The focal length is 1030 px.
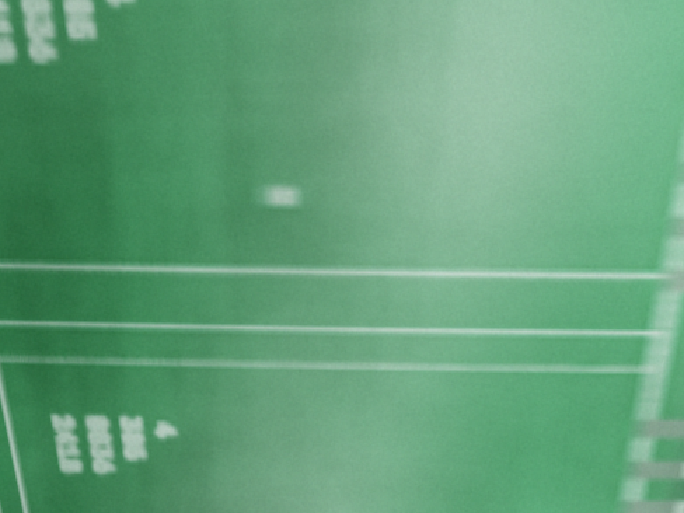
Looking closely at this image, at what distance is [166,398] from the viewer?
3.56 inches

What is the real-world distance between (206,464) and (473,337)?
0.027m

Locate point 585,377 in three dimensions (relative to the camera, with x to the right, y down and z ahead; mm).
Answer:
(21, 10, 88)

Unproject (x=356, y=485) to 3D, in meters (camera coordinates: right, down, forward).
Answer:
(0.001, 0.021, 0.095)

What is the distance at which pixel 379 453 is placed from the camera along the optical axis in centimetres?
9.3

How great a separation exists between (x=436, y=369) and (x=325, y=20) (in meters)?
0.031

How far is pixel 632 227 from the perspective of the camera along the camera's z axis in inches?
3.20

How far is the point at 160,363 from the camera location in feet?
0.291

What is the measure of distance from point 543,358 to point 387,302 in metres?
0.014

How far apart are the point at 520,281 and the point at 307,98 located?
2.3cm

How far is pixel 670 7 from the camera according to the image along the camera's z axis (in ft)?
0.239

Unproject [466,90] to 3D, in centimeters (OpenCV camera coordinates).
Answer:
(0.9, -1.2, 7.6)

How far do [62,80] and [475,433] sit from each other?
46 millimetres

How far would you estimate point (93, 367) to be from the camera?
0.089 meters

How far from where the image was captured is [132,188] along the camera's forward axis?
0.081 m

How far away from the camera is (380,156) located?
7.9cm

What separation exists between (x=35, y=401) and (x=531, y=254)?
4.5 centimetres

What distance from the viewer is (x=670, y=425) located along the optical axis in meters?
0.090
